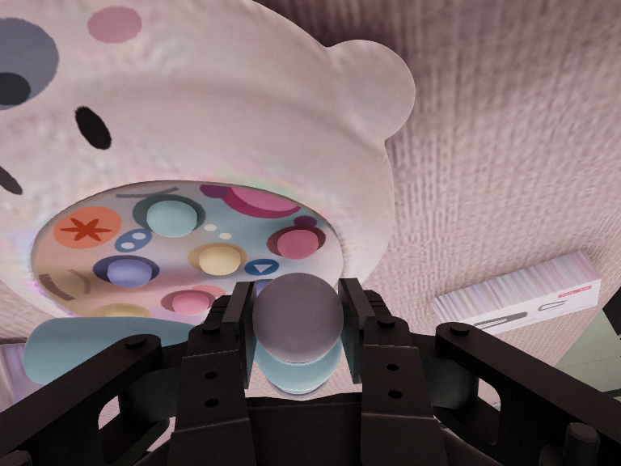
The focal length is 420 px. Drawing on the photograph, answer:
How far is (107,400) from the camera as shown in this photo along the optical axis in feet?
0.30

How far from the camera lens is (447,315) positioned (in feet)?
1.18

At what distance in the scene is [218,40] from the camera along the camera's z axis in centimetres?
12.6

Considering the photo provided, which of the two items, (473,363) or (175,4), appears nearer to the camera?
(473,363)

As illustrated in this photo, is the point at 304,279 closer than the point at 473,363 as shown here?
No

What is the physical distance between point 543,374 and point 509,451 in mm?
19

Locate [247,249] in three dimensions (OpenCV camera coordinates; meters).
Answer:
(-0.027, 0.007, 0.181)

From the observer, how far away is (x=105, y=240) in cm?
16.3

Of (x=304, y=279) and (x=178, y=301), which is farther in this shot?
(x=178, y=301)

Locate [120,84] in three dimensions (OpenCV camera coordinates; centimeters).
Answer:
(-5.8, -4.5, 12.8)

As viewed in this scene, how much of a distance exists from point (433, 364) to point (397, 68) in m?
0.10

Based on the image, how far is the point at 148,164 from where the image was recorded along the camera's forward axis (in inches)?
5.36

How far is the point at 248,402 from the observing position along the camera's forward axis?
0.282ft

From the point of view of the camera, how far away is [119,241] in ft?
0.54

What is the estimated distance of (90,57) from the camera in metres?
0.12

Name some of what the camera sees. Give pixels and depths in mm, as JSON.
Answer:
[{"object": "teal toy hammer", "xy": [299, 331], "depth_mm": 137}, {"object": "white stapler box", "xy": [542, 288], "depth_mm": 334}]

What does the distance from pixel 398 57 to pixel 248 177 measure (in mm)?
72

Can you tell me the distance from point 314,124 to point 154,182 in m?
0.06
